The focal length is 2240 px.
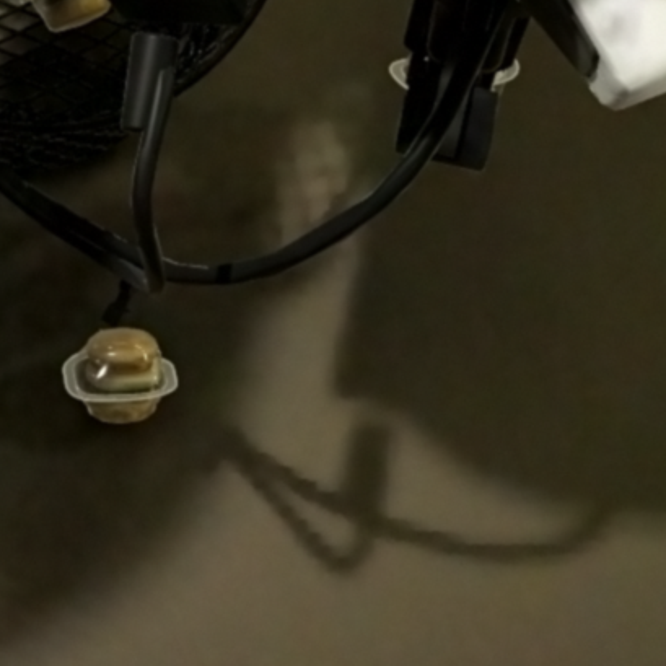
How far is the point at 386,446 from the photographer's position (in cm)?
78.1

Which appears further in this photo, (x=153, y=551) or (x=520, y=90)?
(x=520, y=90)

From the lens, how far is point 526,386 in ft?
2.59

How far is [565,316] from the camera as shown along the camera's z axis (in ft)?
2.62

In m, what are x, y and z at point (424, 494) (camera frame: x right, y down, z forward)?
(0.032, 0.056, 0.778)

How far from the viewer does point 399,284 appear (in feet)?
2.61

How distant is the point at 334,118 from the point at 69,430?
0.489 ft

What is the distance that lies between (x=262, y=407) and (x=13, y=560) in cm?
10.1

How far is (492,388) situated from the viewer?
0.79 meters

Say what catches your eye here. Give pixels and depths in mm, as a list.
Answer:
- black wire mesh basket [194,72]: 694 mm

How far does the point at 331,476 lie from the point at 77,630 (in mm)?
102

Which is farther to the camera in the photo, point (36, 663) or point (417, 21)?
point (36, 663)

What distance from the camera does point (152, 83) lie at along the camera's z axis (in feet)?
1.90

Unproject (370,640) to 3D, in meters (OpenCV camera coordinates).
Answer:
(0.013, 0.105, 0.764)

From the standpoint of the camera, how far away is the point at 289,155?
80.4 centimetres

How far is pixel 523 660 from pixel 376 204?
237 millimetres

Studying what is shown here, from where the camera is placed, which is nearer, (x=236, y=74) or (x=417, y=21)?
(x=417, y=21)

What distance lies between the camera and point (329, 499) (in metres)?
0.77
